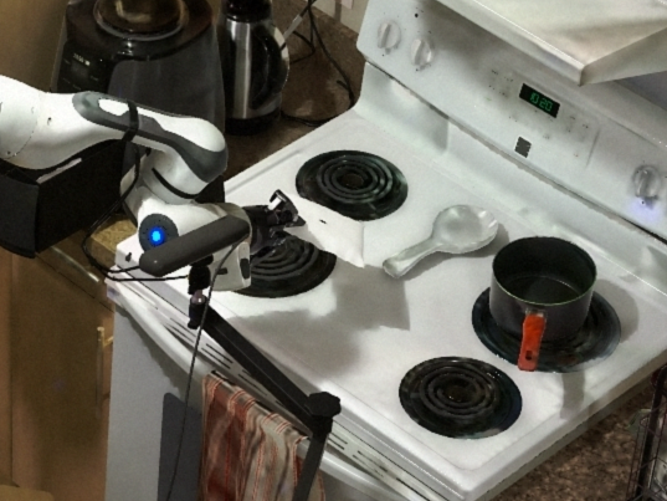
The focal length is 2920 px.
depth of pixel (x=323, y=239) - 449 cm
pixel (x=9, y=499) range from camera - 443 cm
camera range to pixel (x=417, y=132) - 496 cm
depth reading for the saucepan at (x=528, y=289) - 467 cm
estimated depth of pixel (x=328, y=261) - 471 cm
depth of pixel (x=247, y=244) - 432 cm
